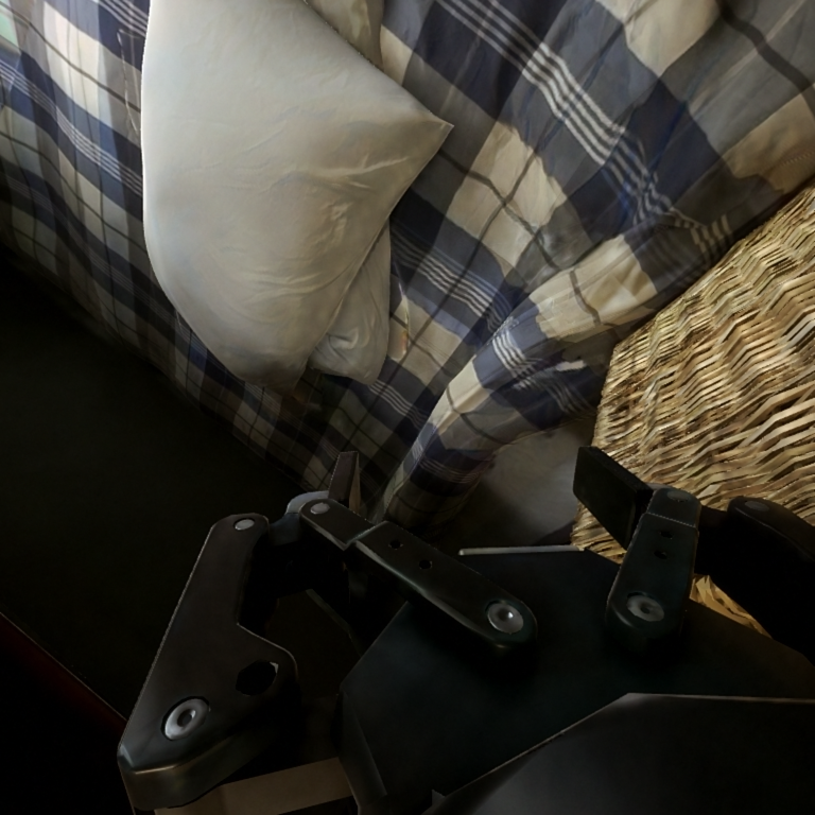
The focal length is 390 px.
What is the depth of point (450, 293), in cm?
75.1
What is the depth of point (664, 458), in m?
0.366
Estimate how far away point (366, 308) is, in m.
0.764
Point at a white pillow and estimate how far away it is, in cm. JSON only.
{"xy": [281, 132], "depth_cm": 54.9}
